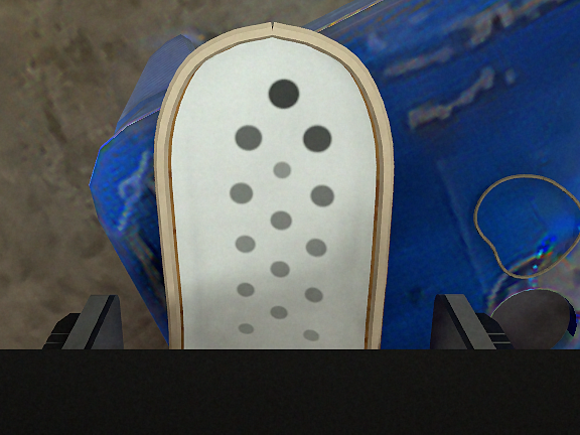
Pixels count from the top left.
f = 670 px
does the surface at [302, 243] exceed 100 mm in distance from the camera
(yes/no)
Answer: yes
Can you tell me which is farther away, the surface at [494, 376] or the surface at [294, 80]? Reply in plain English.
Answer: The surface at [294, 80] is the farther one.
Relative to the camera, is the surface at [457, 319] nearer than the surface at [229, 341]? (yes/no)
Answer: yes
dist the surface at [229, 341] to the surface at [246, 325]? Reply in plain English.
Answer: Roughly 10 mm.
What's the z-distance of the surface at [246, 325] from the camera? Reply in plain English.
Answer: The camera is 207 mm from the surface at [246, 325].
